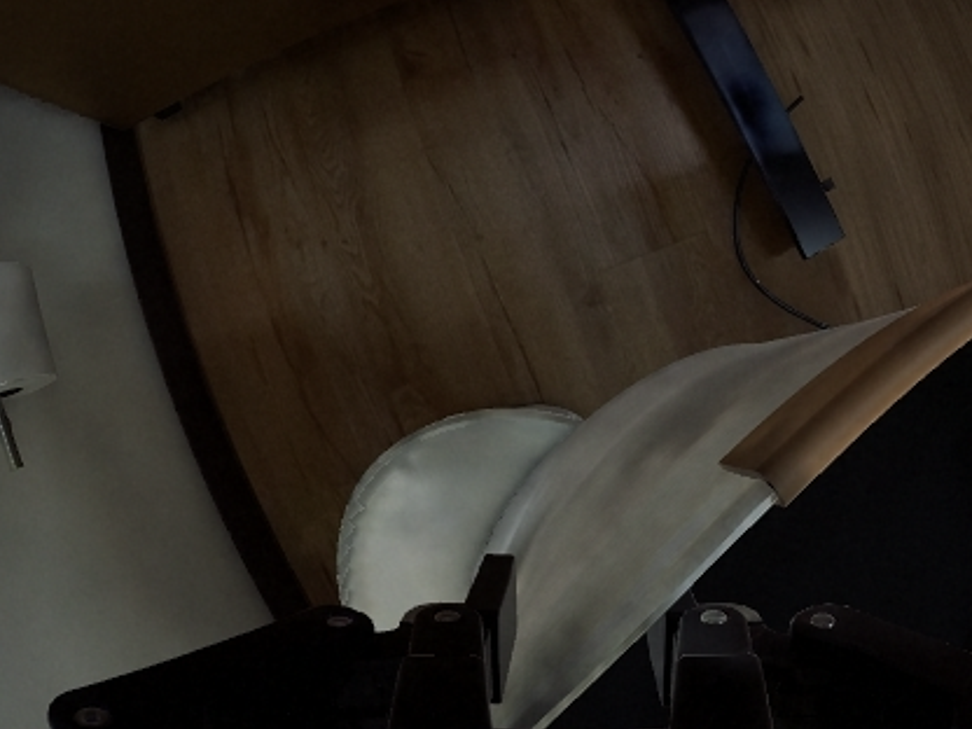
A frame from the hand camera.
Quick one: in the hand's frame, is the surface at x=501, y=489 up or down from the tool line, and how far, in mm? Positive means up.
-53
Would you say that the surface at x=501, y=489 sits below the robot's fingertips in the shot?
no
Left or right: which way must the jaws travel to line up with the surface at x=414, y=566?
left
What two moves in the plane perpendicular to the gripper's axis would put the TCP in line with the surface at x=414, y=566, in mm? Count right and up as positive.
[-131, -120]
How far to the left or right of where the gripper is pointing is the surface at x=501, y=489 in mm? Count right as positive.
-60
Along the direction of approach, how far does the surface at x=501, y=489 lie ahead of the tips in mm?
312
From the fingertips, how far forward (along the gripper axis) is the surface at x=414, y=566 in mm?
311
